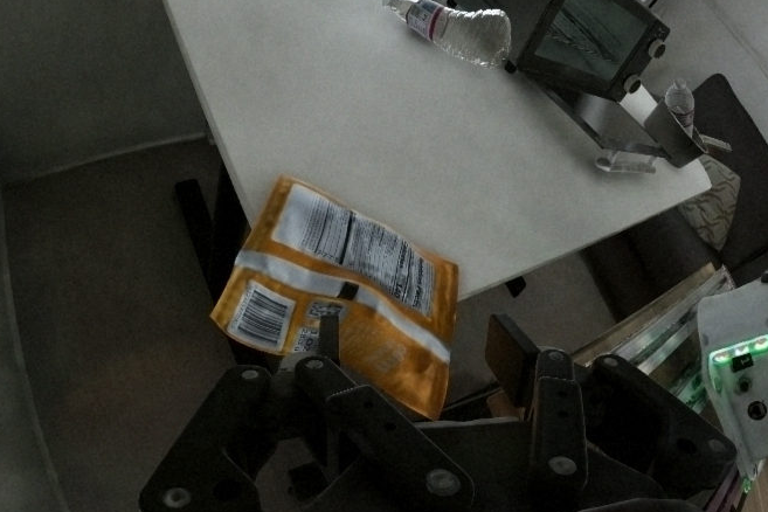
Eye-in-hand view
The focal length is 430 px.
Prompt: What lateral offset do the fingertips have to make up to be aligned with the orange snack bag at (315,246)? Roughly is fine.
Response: Maybe 0.04 m to the left.

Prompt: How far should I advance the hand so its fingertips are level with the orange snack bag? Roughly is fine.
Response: Approx. 0.09 m.

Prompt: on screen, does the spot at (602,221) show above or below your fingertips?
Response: The spot at (602,221) appears above the fingertips in the photo.

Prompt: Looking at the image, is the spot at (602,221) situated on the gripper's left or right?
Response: Right, no doubt.

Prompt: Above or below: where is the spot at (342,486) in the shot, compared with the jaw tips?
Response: In the shot, the spot at (342,486) is below the jaw tips.

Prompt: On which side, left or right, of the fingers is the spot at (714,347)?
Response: Right, I think.

